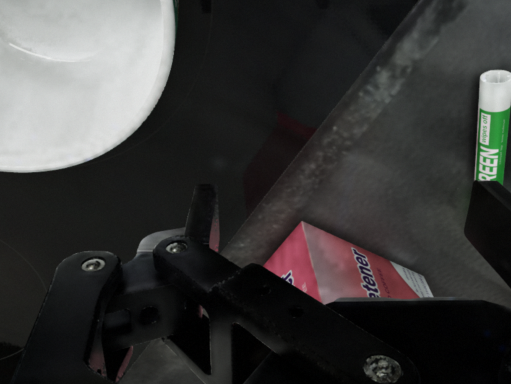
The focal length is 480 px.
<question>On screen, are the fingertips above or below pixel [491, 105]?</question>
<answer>Below.</answer>
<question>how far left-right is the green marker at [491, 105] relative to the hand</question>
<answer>Right by 11.3 cm.</answer>
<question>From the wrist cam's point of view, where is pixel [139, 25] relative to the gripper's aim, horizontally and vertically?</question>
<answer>Left by 8.3 cm / up by 5.1 cm.</answer>
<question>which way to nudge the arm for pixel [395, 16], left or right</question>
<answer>Right.</answer>
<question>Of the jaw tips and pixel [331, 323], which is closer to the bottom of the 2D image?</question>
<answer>Pixel [331, 323].</answer>
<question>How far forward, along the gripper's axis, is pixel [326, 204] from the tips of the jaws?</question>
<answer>14.1 cm.</answer>
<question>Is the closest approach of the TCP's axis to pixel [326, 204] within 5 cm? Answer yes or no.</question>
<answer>No.</answer>
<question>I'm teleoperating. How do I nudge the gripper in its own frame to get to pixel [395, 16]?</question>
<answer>Right by 4.8 cm / up by 5.3 cm / forward by 10.7 cm.</answer>
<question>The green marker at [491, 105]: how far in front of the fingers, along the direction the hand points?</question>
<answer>11.2 cm.</answer>
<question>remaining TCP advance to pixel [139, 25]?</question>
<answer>8.2 cm.</answer>
